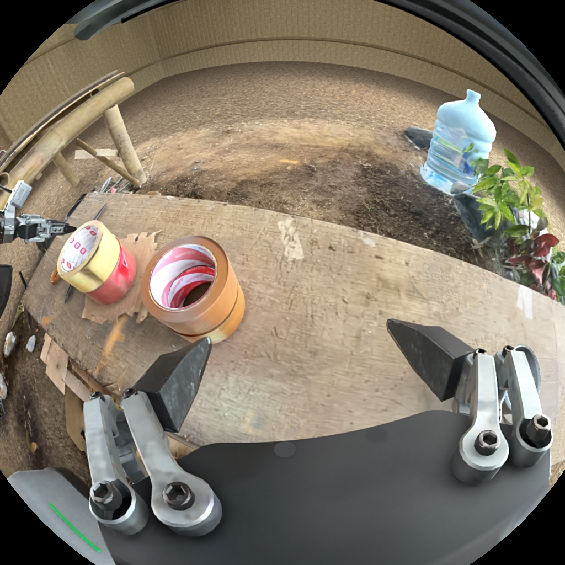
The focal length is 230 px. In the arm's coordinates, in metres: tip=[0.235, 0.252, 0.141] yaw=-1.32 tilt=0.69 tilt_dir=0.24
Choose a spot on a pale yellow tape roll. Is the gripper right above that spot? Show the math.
Pale yellow tape roll: at (89, 257)
Going straight down, the gripper lands at: (296, 361)
Error right in the image ≈ -0.255 m
Error up in the image ≈ 0.117 m
Image right, in the arm's axes = (cos(yaw), sin(yaw)) = (cos(-1.32), sin(-1.32)) = (0.248, -0.969)
Image up, in the arm's axes = (-sin(yaw), cos(yaw)) = (0.969, 0.248)
Move = error right × image right + error up × image up = -0.255 × (0.248, -0.969) + 0.117 × (0.969, 0.248) = (0.050, 0.276) m
Target = tip + move = (0.235, 0.252) + (0.050, 0.276) = (0.285, 0.528) m
Distance to move = √(0.050² + 0.276²) = 0.280 m
Lined up (within 0.02 m)? 0.280 ≥ 0.02, so no
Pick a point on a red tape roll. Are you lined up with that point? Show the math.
Red tape roll: at (126, 264)
Going straight down, the gripper lands at: (296, 361)
Error right in the image ≈ -0.242 m
Error up in the image ≈ 0.143 m
Image right, in the arm's axes = (cos(yaw), sin(yaw)) = (cos(-1.32), sin(-1.32)) = (0.248, -0.969)
Image up, in the arm's axes = (-sin(yaw), cos(yaw)) = (0.969, 0.248)
Move = error right × image right + error up × image up = -0.242 × (0.248, -0.969) + 0.143 × (0.969, 0.248) = (0.079, 0.270) m
Target = tip + move = (0.235, 0.252) + (0.079, 0.270) = (0.314, 0.522) m
Distance to move = √(0.079² + 0.270²) = 0.281 m
Lined up (within 0.02 m)? 0.281 ≥ 0.02, so no
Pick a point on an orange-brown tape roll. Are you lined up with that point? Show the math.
Orange-brown tape roll: at (214, 254)
Going straight down, the gripper lands at: (296, 361)
Error right in the image ≈ -0.076 m
Error up in the image ≈ 0.102 m
Image right, in the arm's axes = (cos(yaw), sin(yaw)) = (cos(-1.32), sin(-1.32)) = (0.248, -0.969)
Image up, in the arm's axes = (-sin(yaw), cos(yaw)) = (0.969, 0.248)
Move = error right × image right + error up × image up = -0.076 × (0.248, -0.969) + 0.102 × (0.969, 0.248) = (0.080, 0.099) m
Target = tip + move = (0.235, 0.252) + (0.080, 0.099) = (0.315, 0.351) m
Distance to move = √(0.080² + 0.099²) = 0.127 m
Lined up (within 0.02 m)? 0.127 ≥ 0.02, so no
